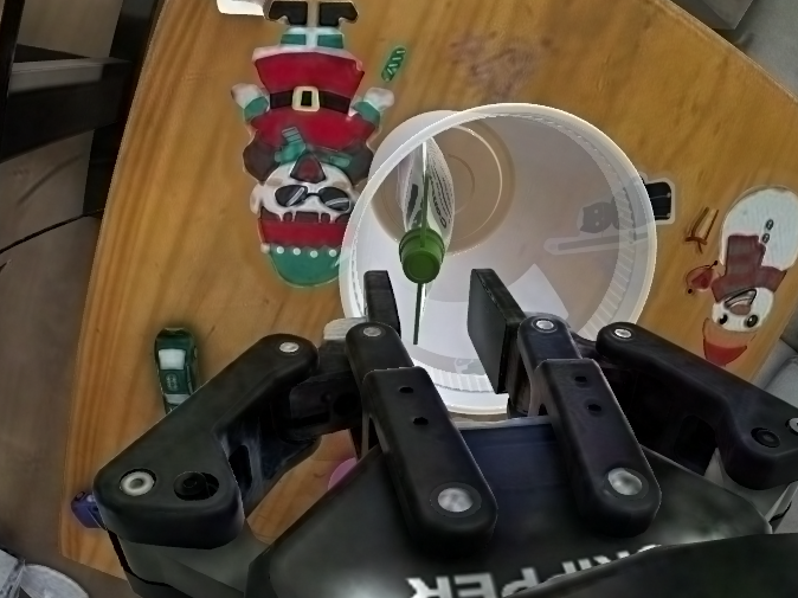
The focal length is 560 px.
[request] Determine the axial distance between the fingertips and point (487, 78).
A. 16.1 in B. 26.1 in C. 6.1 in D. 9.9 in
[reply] C.
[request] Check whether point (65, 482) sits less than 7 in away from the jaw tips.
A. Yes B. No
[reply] B.
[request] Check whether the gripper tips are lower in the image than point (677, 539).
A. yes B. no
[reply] B.
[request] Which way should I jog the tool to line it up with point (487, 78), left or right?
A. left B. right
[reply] B.
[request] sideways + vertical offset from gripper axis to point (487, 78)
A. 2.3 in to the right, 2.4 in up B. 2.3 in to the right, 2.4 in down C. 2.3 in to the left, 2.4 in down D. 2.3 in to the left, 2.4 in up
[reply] A.
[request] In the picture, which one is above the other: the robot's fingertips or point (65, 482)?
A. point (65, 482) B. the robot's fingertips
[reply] B.
